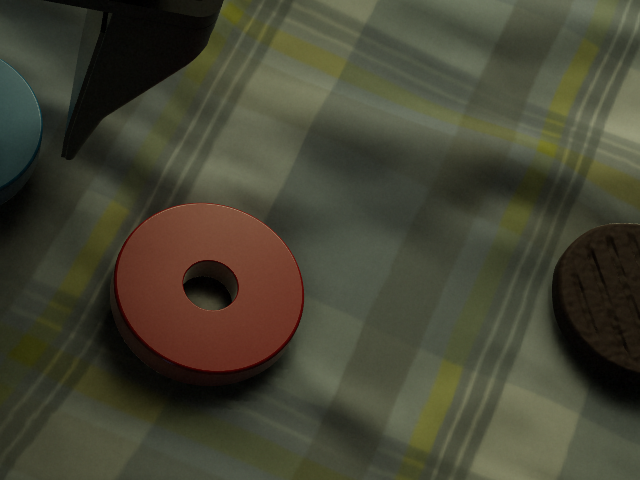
Prompt: Looking at this photo, is the spot at x=29, y=214 or the spot at x=635, y=50 farther from where the picture was taken? Answer in a sentence.
Response: For the spot at x=29, y=214 versus the spot at x=635, y=50, the deeper object is the spot at x=635, y=50.

Prompt: Looking at this photo, is the red disc at x=187, y=355 or the spot at x=628, y=165 farther from where the picture was taken? Answer in a sentence.
Response: For the red disc at x=187, y=355 versus the spot at x=628, y=165, the deeper object is the spot at x=628, y=165.

Prompt: Looking at this photo, is the spot at x=53, y=234 or the spot at x=523, y=10 farther from where the picture was taken? Answer in a sentence.
Response: For the spot at x=53, y=234 versus the spot at x=523, y=10, the deeper object is the spot at x=523, y=10.

Prompt: How far is the spot at x=35, y=254 from where the picture was taken? Answer in a sentence.
Response: The z-distance from the camera to the spot at x=35, y=254 is 37.6 cm.

Prompt: Give me the depth of the spot at x=503, y=362. Answer in a sentence.
Response: The camera is separated from the spot at x=503, y=362 by 39.2 cm.

Prompt: Using depth, how far is the spot at x=635, y=50 from the red disc at x=187, y=355? Answer in a sentence.
Response: From the spot at x=635, y=50 to the red disc at x=187, y=355 it is 16.6 cm.

